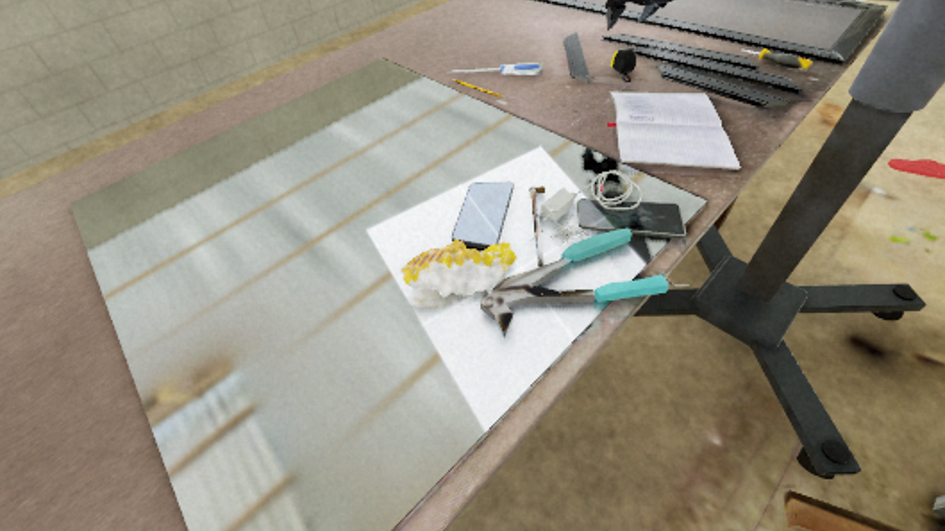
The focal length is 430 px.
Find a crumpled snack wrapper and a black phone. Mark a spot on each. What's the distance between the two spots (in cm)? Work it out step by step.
Crumpled snack wrapper: pixel (477, 265), depth: about 69.3 cm
Black phone: pixel (669, 226), depth: about 72.8 cm
Offset across the image: about 33.4 cm
Depth offset = 72.8 - 69.3 = 3.5 cm
Total distance = sqrt(offset across the image^2 + depth offset^2) = sqrt(33.4^2 + 3.5^2) = 33.6 cm
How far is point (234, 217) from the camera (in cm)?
88.3
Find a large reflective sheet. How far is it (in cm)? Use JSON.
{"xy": [295, 242], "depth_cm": 81.3}
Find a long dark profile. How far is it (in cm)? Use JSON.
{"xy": [694, 50], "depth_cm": 114.8}
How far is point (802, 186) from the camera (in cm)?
107.4
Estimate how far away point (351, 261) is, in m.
0.762
